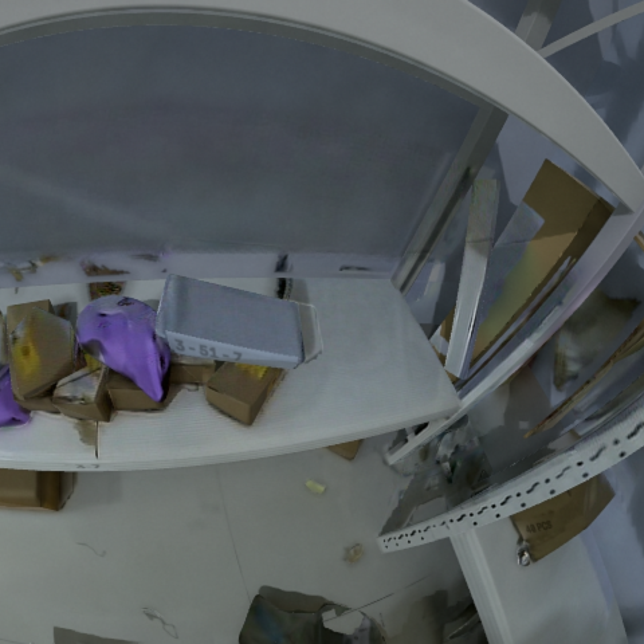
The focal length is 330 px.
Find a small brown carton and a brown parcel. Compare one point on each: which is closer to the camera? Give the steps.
Small brown carton: at (231, 396), depth ≈ 46.7 cm
Brown parcel: at (47, 360), depth ≈ 35.6 cm
Comparison: 35.6 < 46.7
Closer: brown parcel
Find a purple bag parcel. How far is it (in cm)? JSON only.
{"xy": [120, 341], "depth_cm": 43.3}
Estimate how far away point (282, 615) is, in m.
0.511
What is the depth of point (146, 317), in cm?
47.2
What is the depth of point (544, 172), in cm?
49.4
